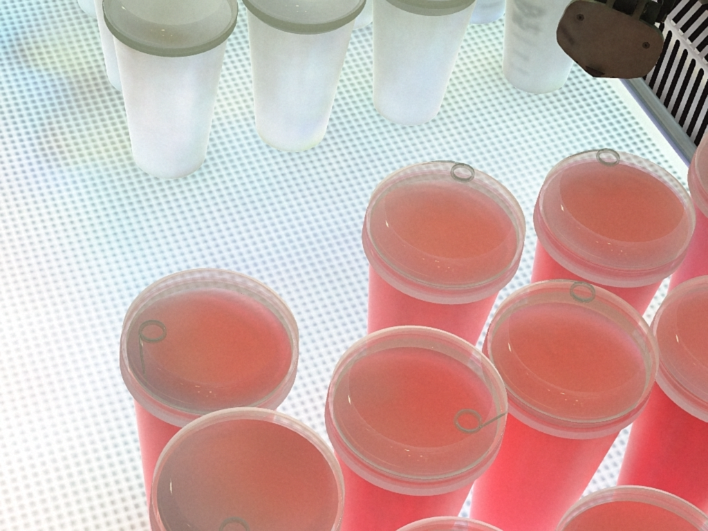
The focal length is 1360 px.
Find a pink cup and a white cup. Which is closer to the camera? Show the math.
Pink cup: at (448, 215), depth ≈ 75.3 cm
White cup: at (180, 103), depth ≈ 95.6 cm
Compare the depths: 75.3 < 95.6
Answer: pink cup
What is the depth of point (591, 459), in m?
0.730
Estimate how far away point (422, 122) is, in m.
1.088
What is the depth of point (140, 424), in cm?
71.4
